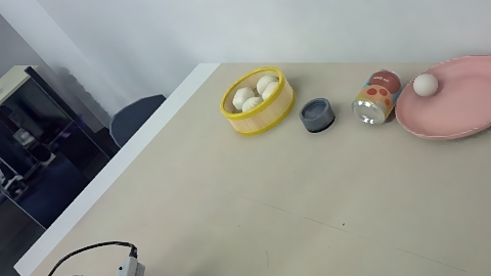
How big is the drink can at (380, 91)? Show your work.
Physical span: about 10.6 cm
Edges: (362, 120), (394, 71)
Span in pixels = sqrt((394 - 362)^2 + (120 - 71)^2) = 59 px
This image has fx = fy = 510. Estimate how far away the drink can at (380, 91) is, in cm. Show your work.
Distance = focal length * physical span / span in pixels = 510 * 10.6 / 59 = 91.6 cm
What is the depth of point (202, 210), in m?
1.047
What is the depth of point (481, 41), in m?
0.868
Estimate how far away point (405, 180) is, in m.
0.803
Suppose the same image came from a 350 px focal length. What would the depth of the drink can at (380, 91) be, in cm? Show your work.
Distance = focal length * physical span / span in pixels = 350 * 10.6 / 59 = 62.9 cm
